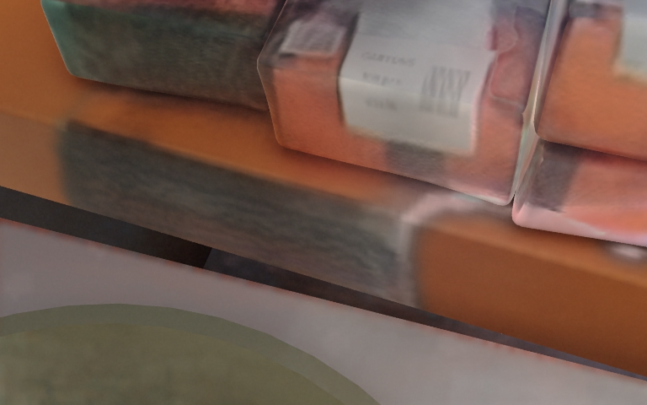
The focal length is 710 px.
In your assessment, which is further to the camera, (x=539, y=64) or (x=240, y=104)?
(x=240, y=104)

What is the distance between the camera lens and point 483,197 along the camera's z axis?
0.32 m

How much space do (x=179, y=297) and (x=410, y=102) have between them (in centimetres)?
12.5

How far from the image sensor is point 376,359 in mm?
282

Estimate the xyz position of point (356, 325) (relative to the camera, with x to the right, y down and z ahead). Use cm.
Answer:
(1.4, 5.0, 29.0)

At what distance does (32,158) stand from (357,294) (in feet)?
2.49

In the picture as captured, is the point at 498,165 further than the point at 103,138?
No

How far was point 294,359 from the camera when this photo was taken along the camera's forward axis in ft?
0.71

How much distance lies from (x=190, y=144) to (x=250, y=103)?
0.116 ft

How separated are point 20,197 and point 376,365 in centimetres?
43.7

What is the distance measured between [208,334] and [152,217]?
0.18m

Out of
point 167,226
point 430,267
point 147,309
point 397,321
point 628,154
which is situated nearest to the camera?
point 147,309

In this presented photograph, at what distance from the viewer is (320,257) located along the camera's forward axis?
0.37m

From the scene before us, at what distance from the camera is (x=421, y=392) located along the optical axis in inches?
10.76

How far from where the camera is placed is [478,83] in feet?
0.91

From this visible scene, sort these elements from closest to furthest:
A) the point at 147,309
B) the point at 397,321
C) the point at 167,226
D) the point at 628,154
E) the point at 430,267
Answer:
the point at 147,309
the point at 628,154
the point at 397,321
the point at 430,267
the point at 167,226

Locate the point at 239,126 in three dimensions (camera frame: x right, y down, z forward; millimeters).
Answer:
(-41, -37, 350)

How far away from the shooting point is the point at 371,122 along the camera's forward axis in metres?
0.30

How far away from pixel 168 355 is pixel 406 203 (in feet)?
0.44

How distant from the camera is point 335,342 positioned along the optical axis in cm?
28.6

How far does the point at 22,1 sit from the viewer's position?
0.41 m

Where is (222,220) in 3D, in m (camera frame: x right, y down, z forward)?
(-0.052, 0.009, 0.372)

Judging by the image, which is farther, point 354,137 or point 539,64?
point 354,137
